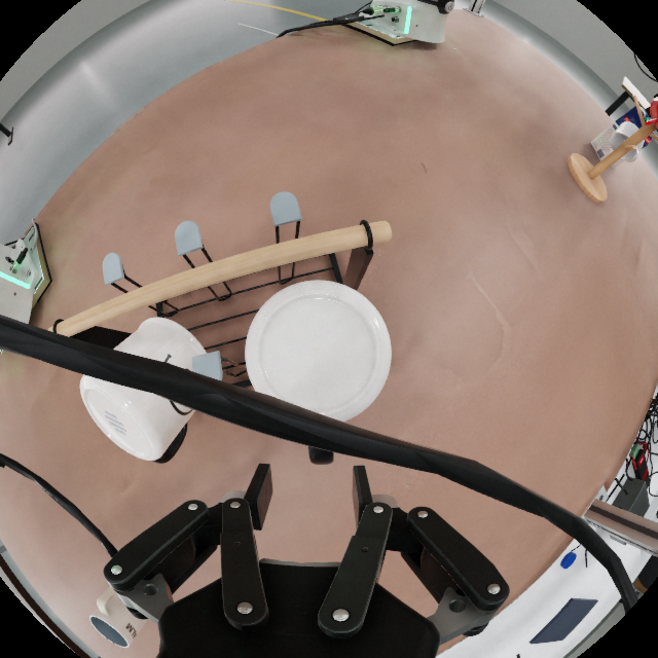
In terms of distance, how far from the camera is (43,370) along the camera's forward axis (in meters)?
0.300

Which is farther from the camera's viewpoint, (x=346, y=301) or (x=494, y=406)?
(x=494, y=406)

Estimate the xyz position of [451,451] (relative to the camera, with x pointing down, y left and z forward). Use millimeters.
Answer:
(151, -151, 305)

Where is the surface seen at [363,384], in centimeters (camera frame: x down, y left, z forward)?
(3.1, -2.0, 15.9)

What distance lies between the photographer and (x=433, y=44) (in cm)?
42.2

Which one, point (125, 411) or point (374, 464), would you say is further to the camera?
point (374, 464)

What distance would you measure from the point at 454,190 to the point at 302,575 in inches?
17.50

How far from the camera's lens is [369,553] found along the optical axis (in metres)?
0.074

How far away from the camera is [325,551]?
28.4cm

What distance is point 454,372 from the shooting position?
12.52 inches

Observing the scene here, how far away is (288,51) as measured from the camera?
15.62 inches

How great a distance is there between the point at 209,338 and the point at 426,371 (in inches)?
10.19

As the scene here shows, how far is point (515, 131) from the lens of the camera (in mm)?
383

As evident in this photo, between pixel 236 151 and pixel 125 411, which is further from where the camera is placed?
pixel 236 151

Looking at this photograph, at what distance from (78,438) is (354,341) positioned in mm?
445

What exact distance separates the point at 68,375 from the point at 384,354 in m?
0.458

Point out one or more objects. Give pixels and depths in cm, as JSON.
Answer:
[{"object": "wooden cup stand", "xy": [578, 161], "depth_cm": 36.8}, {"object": "black rack", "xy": [190, 234], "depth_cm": 17.6}]

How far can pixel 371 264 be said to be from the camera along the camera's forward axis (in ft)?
1.091
